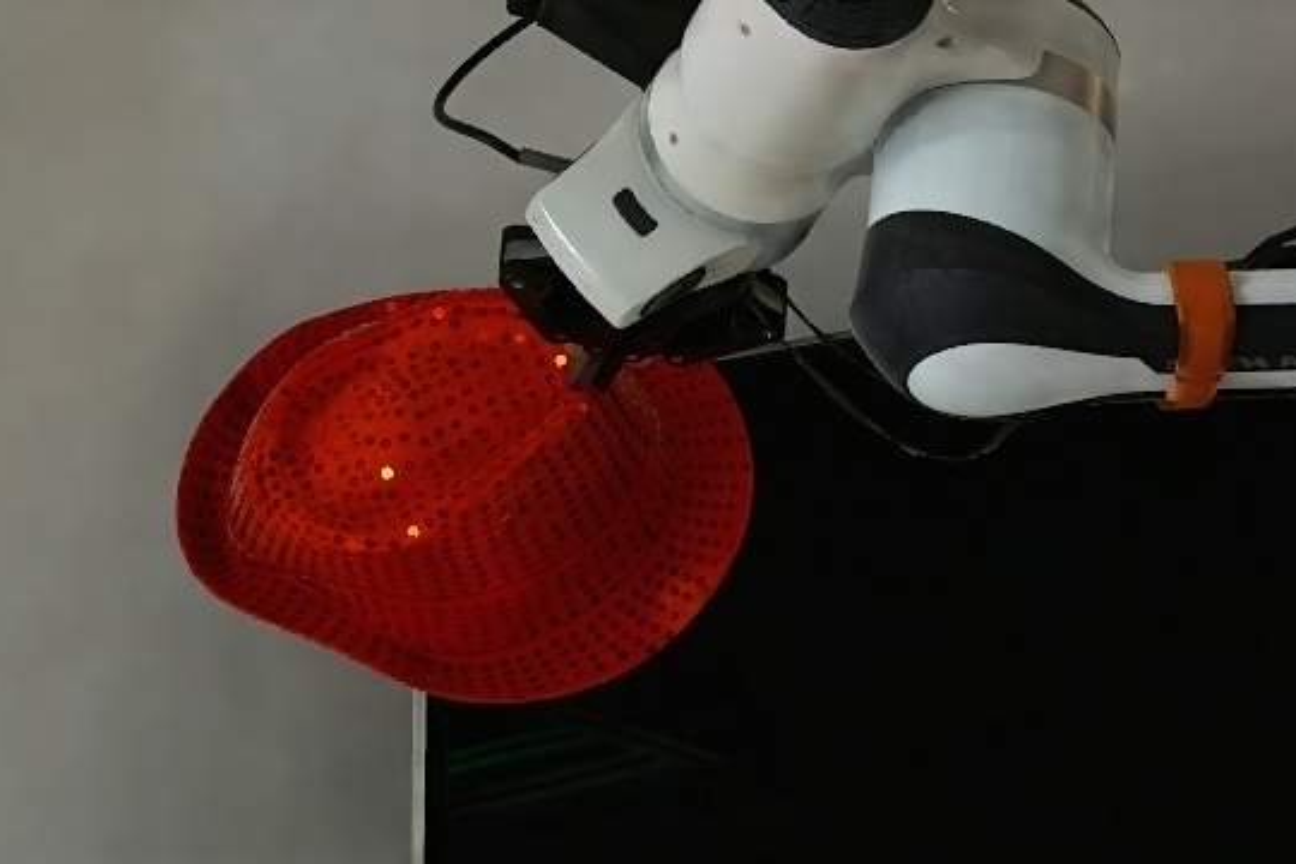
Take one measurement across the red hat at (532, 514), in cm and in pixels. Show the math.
Physical span ≈ 24.6 cm
Opposite edges: (212, 403), (720, 580)
Span in the image = √((720 - 212)² + (580 - 403)²) = 538 px
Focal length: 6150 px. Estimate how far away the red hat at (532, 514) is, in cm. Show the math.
Distance = focal length · physical span / span in the image = 6150 · 24.6 / 538 = 281.2 cm
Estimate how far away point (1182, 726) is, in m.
3.09
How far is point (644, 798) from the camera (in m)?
2.87
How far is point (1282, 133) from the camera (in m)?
3.33
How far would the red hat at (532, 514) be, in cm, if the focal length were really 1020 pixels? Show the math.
Distance = focal length · physical span / span in the image = 1020 · 24.6 / 538 = 46.6 cm
